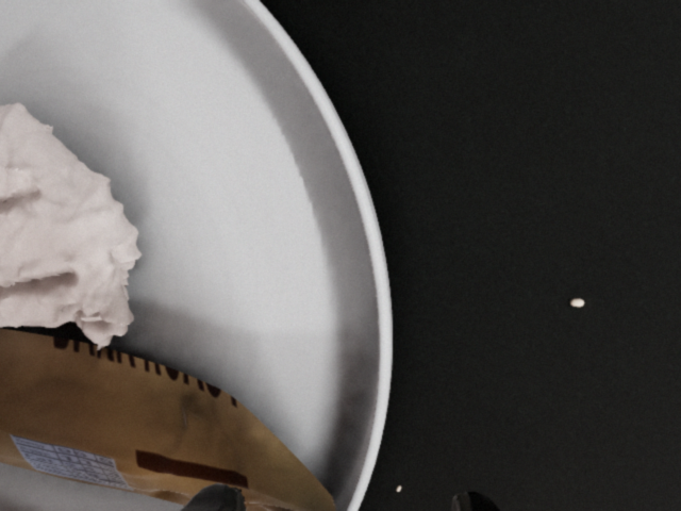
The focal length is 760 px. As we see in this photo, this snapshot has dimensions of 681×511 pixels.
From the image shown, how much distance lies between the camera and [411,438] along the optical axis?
0.170 m

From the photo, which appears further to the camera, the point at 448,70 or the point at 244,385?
the point at 244,385

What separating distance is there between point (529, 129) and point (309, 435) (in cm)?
8.5

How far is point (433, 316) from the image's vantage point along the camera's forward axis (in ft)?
0.534

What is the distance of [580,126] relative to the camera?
144 millimetres

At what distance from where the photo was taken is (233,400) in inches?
6.70

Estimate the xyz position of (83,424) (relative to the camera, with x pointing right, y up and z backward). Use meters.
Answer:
(-0.062, -0.041, -0.185)

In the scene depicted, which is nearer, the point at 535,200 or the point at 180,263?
the point at 535,200

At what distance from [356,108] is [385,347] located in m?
0.052

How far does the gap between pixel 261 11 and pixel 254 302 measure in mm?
67

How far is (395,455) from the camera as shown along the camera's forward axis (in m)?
0.173

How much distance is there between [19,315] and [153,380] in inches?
1.33

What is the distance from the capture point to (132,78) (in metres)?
0.177

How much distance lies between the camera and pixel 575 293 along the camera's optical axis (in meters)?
0.150

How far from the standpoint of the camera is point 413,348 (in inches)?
6.54

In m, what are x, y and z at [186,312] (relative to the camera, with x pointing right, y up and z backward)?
(-0.037, -0.014, -0.184)

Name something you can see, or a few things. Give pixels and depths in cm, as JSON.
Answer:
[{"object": "crumpled white tissue", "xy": [28, 209], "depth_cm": 16.8}]

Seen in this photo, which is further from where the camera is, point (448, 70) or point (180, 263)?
point (180, 263)
